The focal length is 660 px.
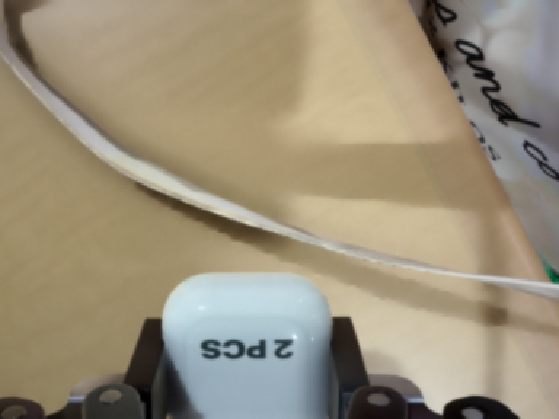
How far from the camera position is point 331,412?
165mm

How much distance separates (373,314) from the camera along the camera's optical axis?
0.291 metres

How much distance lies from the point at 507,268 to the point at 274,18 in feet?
0.483

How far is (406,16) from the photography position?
28.2cm

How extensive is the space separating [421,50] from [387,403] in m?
0.184

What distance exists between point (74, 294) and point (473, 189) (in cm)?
17.9

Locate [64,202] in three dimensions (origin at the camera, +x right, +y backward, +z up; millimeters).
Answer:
(-93, -282, 3)

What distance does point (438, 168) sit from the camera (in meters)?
0.286

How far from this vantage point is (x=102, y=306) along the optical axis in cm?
28.7

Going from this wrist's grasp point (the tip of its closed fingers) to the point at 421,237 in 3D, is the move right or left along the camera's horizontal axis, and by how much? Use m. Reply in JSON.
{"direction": "right", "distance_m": 0.070}

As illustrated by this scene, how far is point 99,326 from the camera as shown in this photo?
28.8 cm

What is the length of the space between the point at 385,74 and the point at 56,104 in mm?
136

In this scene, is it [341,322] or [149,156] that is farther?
[149,156]

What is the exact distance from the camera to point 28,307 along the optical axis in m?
0.286

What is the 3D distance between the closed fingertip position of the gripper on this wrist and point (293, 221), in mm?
106

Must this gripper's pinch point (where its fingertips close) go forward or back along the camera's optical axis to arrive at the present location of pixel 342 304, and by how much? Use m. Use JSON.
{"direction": "forward", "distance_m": 0.104}

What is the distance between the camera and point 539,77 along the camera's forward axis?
31.4cm

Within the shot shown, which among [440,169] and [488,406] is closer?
[488,406]

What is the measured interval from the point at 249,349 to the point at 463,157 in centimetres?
16.1

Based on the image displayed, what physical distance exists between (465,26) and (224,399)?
0.253 m

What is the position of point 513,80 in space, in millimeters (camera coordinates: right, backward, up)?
(116, -333, 64)

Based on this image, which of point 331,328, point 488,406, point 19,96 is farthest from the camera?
point 19,96

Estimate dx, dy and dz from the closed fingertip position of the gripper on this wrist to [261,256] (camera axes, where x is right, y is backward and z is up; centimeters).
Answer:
(0.1, -10.1, 1.8)

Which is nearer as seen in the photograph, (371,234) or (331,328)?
(331,328)

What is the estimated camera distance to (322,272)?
0.289 meters

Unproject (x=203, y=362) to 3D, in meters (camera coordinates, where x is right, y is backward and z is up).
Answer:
(-0.019, -0.163, -0.038)

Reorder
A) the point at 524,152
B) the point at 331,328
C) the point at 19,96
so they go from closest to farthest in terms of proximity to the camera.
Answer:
the point at 331,328, the point at 19,96, the point at 524,152
